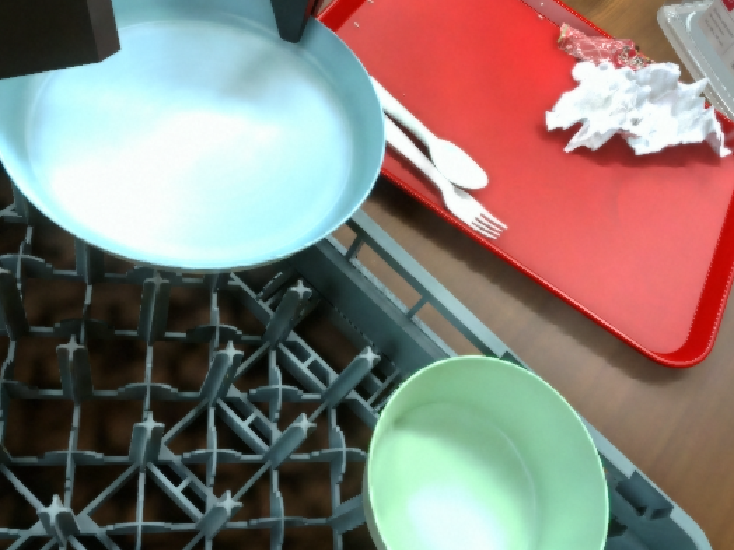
Prompt: depth from camera for point (719, 525)
Tell me briefly.
Response: Depth: 20.3 inches.

Prompt: Estimate depth: the green bowl at (472, 503). Tell me briefly.
Response: Its depth is about 14.3 inches.

Prompt: depth from camera for the white crumpled napkin at (681, 125)
Tell me briefly.
Response: That's 25.7 inches.

Prompt: what depth is the white spoon at (439, 151) at
Tell me briefly.
Response: It's about 22.5 inches away.

Prompt: What depth would a depth sensor at the camera report for the white fork at (468, 210)? Tell me briefly.
Response: It's 22.1 inches away.

